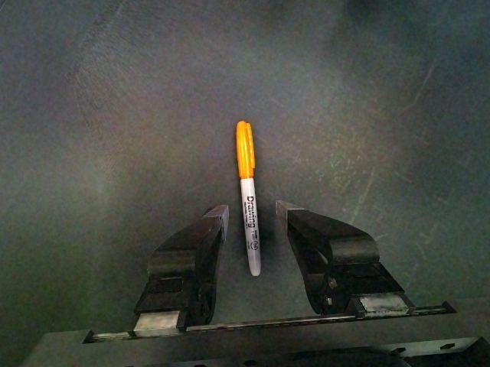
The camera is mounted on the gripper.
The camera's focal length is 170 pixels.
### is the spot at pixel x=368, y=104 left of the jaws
No

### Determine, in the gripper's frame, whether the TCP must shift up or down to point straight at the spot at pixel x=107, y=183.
Up

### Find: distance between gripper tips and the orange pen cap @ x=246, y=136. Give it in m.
0.062 m

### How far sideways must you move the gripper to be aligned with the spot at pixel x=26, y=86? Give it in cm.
20.8 cm to the left

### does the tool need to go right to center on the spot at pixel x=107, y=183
No

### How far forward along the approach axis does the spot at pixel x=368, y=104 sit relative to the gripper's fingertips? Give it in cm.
5.6 cm

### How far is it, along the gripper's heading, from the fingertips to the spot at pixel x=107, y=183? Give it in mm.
23 mm

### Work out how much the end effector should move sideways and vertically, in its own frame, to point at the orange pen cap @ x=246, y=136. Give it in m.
0.003 m to the left, then 0.054 m up

